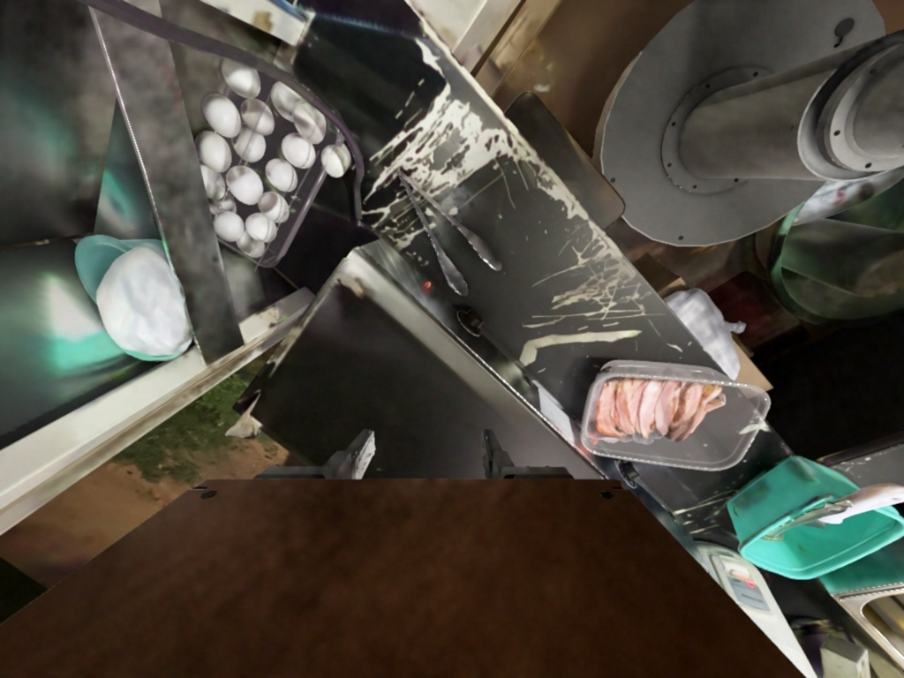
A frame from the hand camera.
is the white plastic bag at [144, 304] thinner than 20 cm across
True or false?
true
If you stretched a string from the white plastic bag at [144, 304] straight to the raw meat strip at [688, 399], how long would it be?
about 71.9 cm
